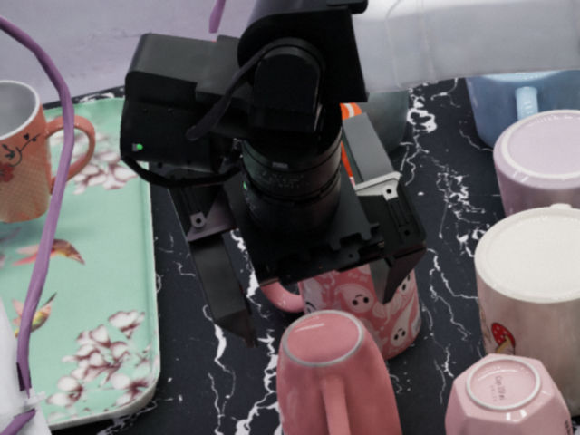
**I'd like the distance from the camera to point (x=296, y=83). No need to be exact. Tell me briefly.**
76 centimetres from the camera.

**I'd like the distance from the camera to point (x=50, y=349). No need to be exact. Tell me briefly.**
119 centimetres from the camera.

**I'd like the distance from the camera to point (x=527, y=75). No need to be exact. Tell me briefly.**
124 centimetres from the camera.

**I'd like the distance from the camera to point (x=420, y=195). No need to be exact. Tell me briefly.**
127 centimetres from the camera.

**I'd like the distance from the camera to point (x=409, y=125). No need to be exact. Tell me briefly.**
136 centimetres from the camera.

